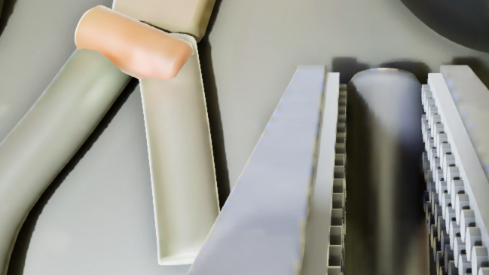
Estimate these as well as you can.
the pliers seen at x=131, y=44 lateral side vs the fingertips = left
